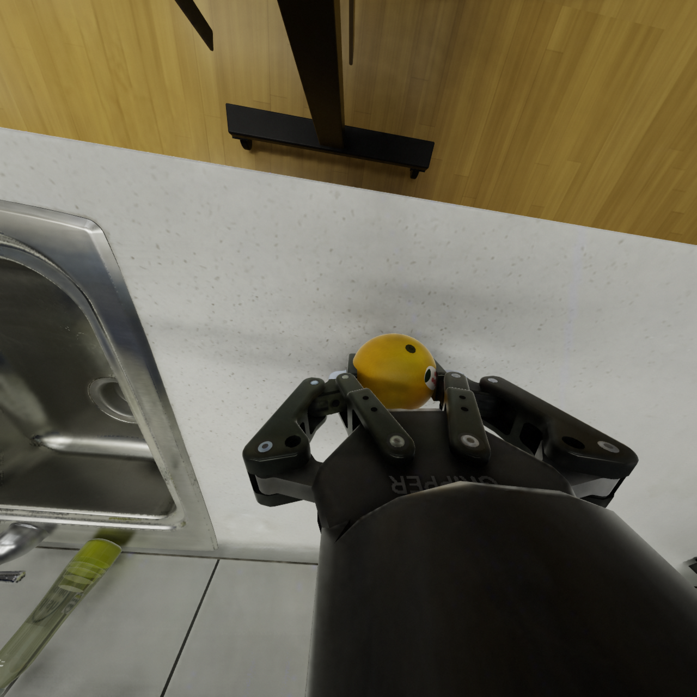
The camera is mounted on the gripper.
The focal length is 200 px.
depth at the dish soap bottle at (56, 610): 30.0 cm.
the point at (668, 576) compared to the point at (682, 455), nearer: The point at (668, 576).
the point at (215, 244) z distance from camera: 15.2 cm.
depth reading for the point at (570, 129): 72.9 cm.
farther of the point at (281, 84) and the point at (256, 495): The point at (281, 84).
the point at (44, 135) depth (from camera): 12.5 cm.
